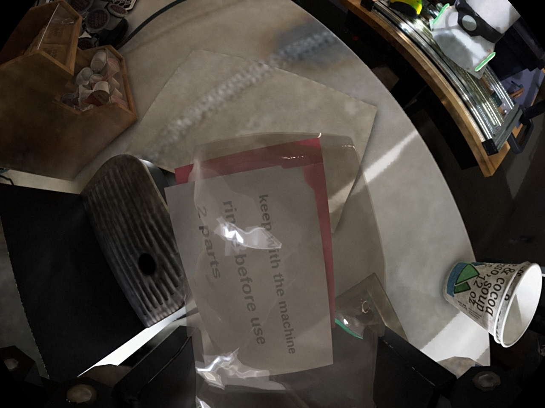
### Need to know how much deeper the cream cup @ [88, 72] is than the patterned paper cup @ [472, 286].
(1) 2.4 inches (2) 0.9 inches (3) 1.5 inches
(1)

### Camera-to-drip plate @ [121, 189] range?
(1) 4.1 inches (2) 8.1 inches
(2)

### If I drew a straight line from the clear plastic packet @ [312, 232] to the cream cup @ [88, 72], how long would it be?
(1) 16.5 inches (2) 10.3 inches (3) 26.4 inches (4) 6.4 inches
(1)

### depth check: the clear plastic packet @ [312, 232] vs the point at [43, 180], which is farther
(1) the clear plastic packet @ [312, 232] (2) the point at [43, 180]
(2)

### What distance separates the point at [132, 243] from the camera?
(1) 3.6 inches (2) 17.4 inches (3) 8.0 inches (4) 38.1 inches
(3)

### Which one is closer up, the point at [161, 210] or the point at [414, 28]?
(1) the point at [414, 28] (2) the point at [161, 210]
(2)

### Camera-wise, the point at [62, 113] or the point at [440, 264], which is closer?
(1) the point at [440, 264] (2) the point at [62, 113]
(2)

